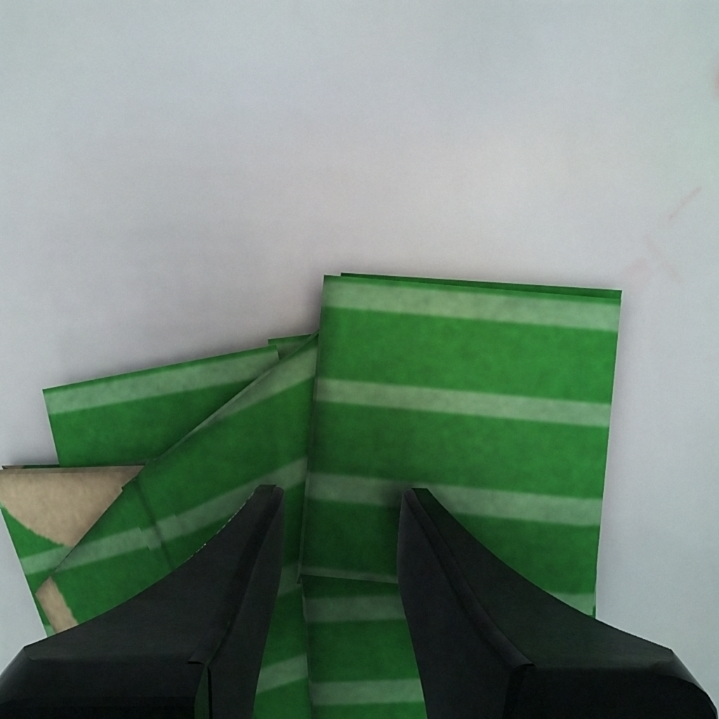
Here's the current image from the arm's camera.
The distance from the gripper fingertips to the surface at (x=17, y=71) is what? Approx. 180 millimetres.
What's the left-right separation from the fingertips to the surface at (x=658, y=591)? Right by 100 millimetres.
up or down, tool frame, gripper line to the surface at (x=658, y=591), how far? Down by 40 millimetres.
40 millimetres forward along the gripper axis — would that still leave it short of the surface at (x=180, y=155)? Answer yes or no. Yes.
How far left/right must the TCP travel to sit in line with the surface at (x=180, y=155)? Left by 50 millimetres.
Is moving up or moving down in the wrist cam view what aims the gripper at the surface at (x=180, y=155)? Up.
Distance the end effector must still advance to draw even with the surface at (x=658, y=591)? Approx. 17 millimetres.
